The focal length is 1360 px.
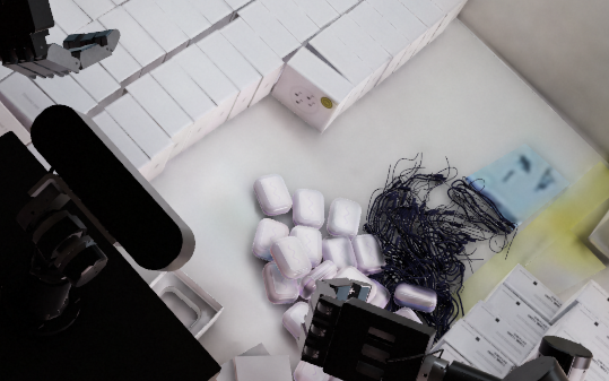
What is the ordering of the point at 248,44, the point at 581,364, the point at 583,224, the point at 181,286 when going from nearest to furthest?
the point at 581,364 < the point at 181,286 < the point at 248,44 < the point at 583,224

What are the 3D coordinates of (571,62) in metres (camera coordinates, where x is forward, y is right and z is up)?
(2.207, 0.432, 0.207)

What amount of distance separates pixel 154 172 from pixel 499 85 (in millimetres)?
648

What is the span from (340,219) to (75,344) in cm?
93.7

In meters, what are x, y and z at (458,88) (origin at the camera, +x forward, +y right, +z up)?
(2.253, 0.254, 0.168)

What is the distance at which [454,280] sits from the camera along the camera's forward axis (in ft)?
6.785

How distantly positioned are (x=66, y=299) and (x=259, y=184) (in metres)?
0.899

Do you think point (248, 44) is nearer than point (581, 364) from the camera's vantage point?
No

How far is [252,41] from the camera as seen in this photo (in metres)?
2.058

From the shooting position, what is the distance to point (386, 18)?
216.1cm

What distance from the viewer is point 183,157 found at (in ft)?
6.649

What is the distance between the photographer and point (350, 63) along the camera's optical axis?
2.095 meters

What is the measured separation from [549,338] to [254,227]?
51.3 cm

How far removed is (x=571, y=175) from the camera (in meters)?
2.237

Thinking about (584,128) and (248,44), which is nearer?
(248,44)

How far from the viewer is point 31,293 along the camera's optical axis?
109.4 centimetres

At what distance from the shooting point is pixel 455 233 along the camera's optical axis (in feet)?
6.845
